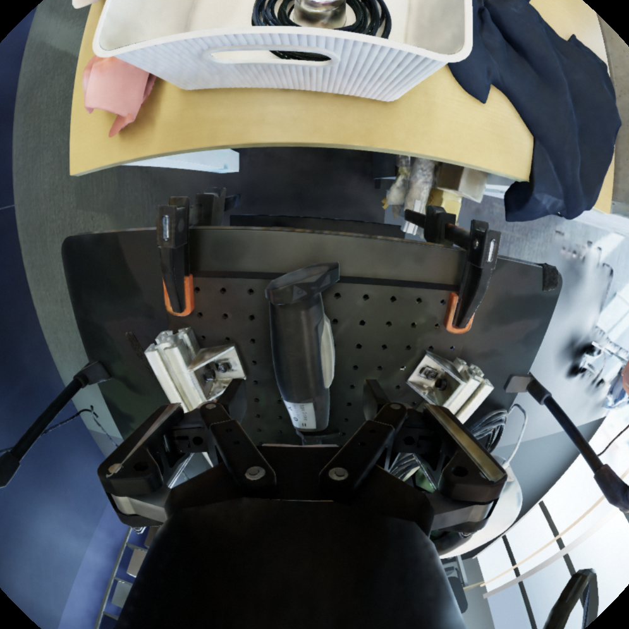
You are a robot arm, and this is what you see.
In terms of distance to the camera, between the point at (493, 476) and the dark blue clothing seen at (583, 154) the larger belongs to the dark blue clothing seen at (583, 154).
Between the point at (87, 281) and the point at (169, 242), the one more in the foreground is the point at (169, 242).
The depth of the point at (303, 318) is 218 millimetres.
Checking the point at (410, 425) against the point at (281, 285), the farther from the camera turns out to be the point at (281, 285).
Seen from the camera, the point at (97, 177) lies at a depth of 958 millimetres.
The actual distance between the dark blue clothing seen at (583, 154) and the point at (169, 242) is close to 575 millimetres.
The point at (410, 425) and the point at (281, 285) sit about 135 millimetres from each other.
